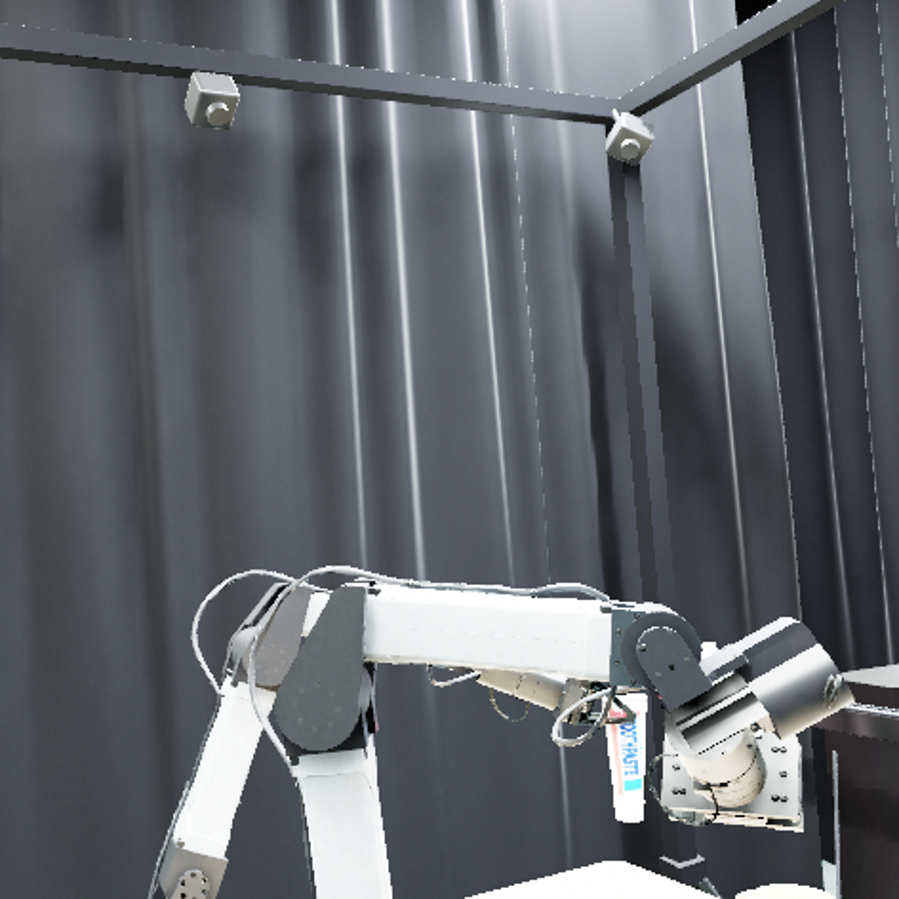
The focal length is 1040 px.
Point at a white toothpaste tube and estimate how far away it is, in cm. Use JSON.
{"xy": [623, 749], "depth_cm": 133.4}
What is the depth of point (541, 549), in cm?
241.0
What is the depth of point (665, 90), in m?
2.240
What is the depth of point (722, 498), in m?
2.477
